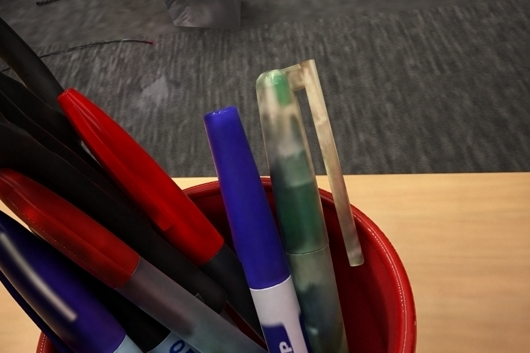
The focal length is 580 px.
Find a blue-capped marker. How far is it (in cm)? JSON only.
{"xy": [289, 321], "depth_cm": 14.7}
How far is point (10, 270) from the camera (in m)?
0.131
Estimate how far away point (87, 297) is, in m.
0.137
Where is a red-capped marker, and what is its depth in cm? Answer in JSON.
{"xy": [152, 281], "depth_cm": 13.9}
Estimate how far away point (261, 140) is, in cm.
186.5
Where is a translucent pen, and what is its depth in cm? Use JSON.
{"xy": [307, 279], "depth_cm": 14.8}
